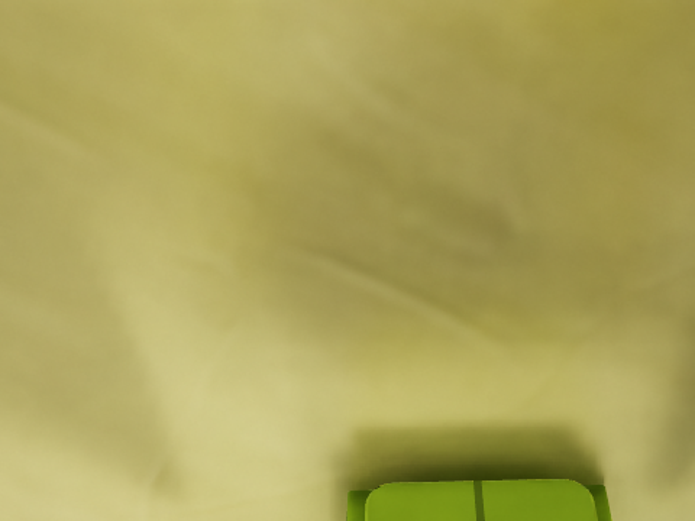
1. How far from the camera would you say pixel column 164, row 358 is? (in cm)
11.3 cm
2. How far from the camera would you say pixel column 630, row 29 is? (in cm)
8.6 cm
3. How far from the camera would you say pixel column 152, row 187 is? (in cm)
9.8 cm
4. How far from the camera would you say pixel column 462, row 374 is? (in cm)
11.3 cm
